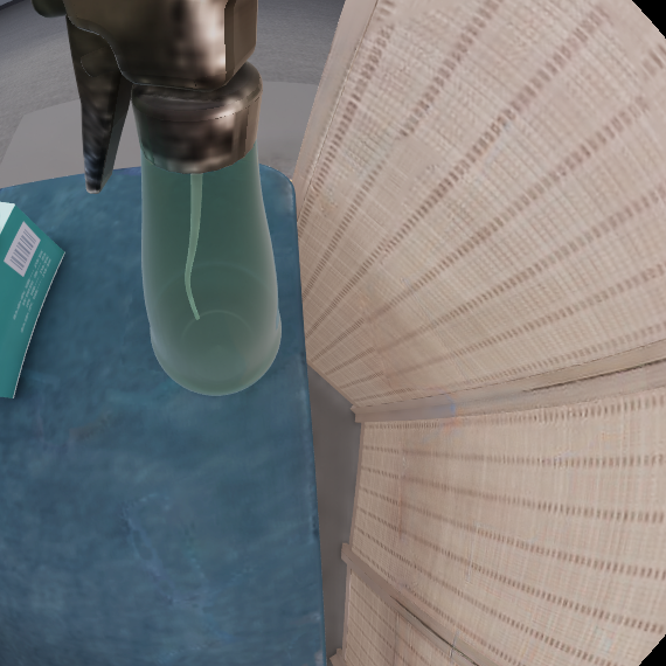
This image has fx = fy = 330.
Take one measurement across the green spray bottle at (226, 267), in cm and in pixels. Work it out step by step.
Real size ≈ 5.3 cm
Opposite edges: (142, 276), (274, 263)
Size in pixels = √((274 − 142)² + (276 − 263)²) = 133 px
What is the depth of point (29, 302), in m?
0.244
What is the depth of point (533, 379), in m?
0.380
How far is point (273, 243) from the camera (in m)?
0.333
